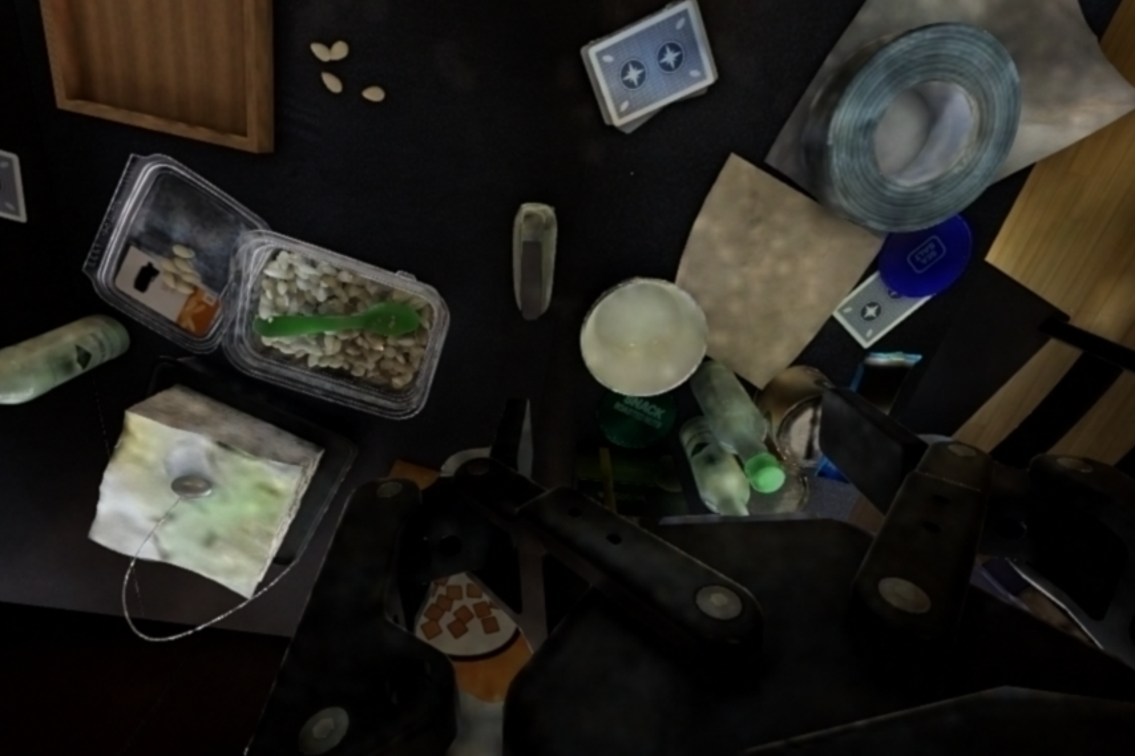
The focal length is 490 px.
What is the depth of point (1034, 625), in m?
0.069
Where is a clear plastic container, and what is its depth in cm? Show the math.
Pixel: (301, 378)
Edges: (226, 293), (438, 358)
Apparent span = √((438 − 226)² + (358 − 293)²) = 222 px
True span ≈ 18.9 cm
Depth = focal length × true span / apparent span = 490 × 18.9 / 222 = 41.7 cm
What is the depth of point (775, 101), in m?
0.424
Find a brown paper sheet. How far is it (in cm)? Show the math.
Pixel: (739, 262)
Edges: (714, 359), (807, 197)
Apparent span = √((807 − 714)² + (359 − 197)²) = 187 px
True span ≈ 17.9 cm
Depth = focal length × true span / apparent span = 490 × 17.9 / 187 = 46.9 cm
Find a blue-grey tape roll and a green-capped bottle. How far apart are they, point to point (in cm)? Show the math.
Blue-grey tape roll: pixel (970, 61), depth ≈ 37.2 cm
Green-capped bottle: pixel (88, 346), depth ≈ 46.4 cm
Offset across the image ≈ 79.5 cm
Depth offset = 46.4 − 37.2 = 9.2 cm
Total distance = √(offset across the image² + depth offset²) = √(79.5² + 9.2²) = 80.0 cm
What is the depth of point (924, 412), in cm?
86.7
